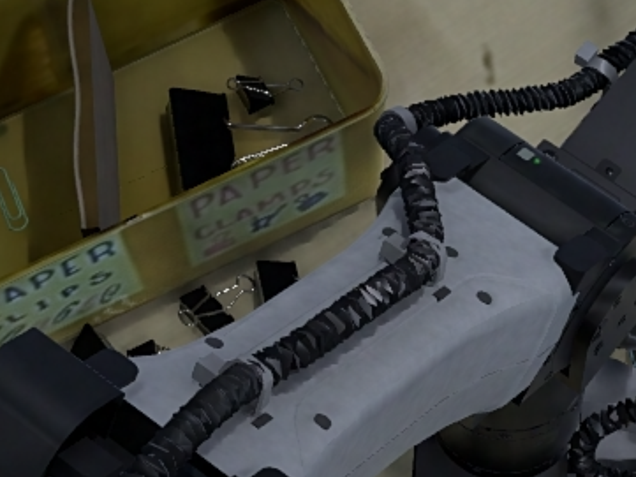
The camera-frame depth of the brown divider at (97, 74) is 102.8 centimeters.
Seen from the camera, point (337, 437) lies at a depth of 60.5 centimeters.
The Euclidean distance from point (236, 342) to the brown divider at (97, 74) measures 42.9 centimeters.
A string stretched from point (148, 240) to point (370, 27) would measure 17.9 centimeters.
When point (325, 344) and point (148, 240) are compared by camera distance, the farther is point (148, 240).
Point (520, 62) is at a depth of 109.3 centimeters.
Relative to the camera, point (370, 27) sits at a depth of 110.5 centimeters.
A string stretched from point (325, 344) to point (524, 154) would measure 16.4 centimeters.
